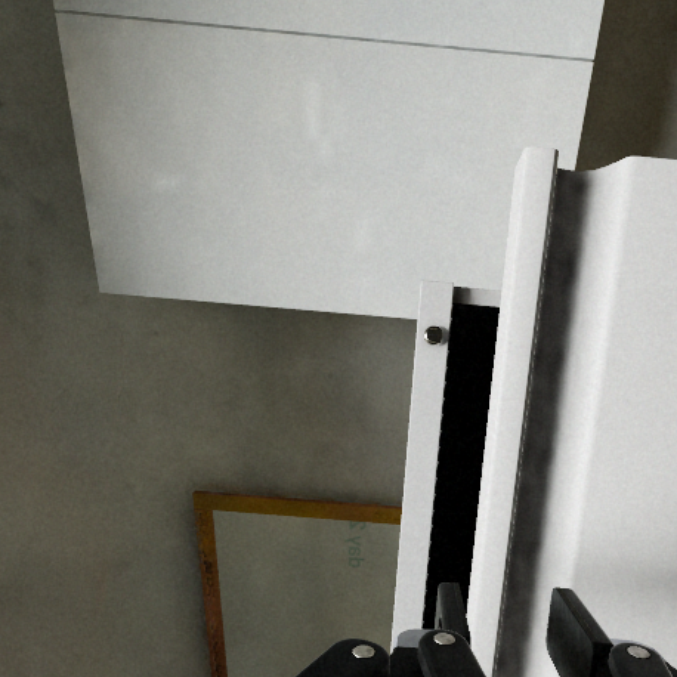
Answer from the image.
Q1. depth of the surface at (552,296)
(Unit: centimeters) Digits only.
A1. 18.8

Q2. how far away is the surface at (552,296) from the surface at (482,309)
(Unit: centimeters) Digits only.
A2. 42.0

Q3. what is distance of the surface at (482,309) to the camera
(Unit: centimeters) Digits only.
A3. 59.5

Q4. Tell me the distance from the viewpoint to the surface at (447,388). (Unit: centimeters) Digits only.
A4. 89.7

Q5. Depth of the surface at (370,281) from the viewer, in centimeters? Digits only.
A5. 86.4

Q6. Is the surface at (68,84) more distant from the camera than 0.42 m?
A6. Yes

